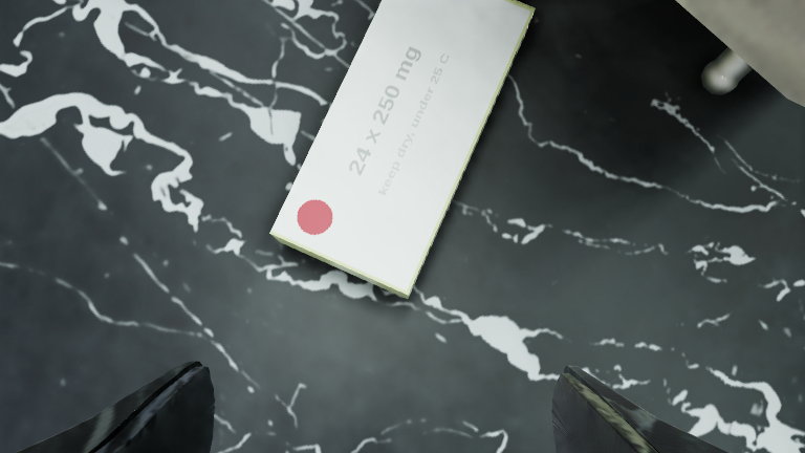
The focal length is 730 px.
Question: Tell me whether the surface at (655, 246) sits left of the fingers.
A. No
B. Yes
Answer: A. No

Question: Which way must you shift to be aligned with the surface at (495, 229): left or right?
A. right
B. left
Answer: A. right

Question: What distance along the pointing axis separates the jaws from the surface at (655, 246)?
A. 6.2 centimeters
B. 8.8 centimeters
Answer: B. 8.8 centimeters

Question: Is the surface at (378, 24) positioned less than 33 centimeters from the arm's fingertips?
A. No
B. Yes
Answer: B. Yes

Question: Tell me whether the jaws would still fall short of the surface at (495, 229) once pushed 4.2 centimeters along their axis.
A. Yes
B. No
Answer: A. Yes

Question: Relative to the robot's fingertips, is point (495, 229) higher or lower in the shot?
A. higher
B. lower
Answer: A. higher

